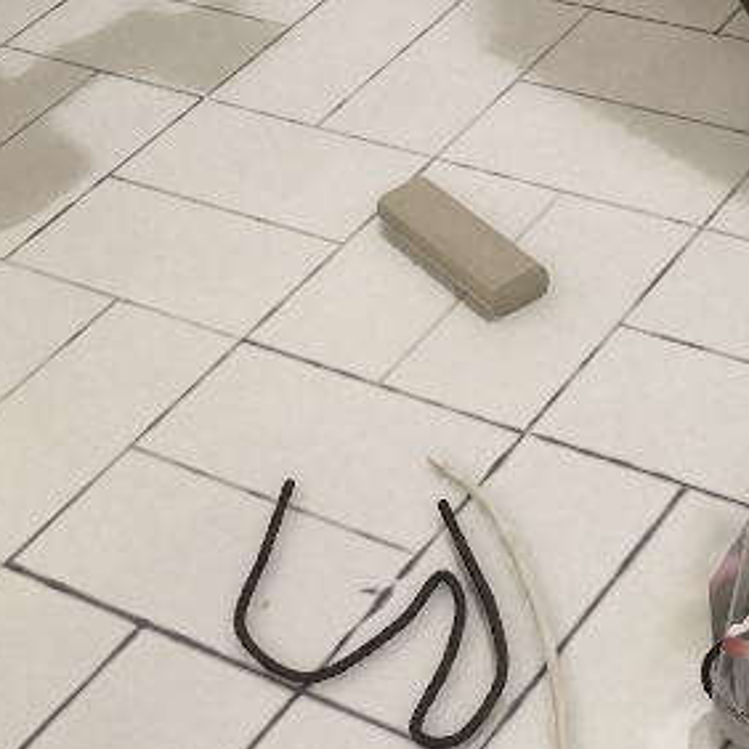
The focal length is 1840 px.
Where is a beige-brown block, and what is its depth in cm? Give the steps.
Location: (513, 288)
Edges: (441, 270), (482, 220)
Span in the image = sqrt((482 - 441)^2 + (270 - 220)^2) = 65 px
Real span ≈ 4.0 cm
Distance = focal length * real span / span in the image = 1840 * 4.0 / 65 = 113.2 cm
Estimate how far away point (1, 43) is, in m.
1.376
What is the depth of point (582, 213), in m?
1.137
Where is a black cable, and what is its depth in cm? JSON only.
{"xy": [460, 596], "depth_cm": 90.7}
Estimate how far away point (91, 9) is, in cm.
139.9
